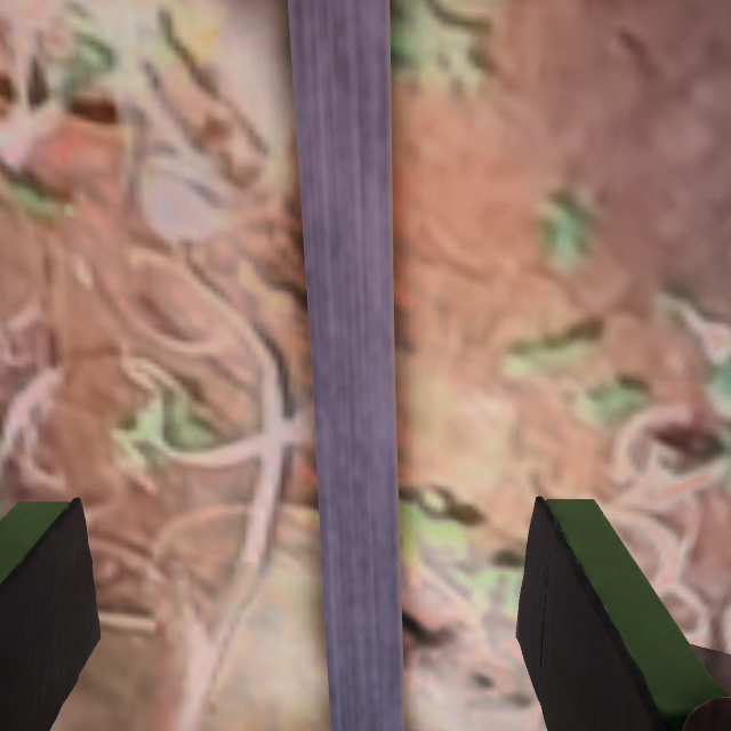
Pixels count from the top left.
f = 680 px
In the comparison between point (x=40, y=682) and the long flat strip at (x=350, y=398), the closer to the camera is point (x=40, y=682).
Seen from the camera, point (x=604, y=707) lies at a depth of 0.07 m.
The z-distance from the camera to point (x=64, y=505) is 0.09 m.
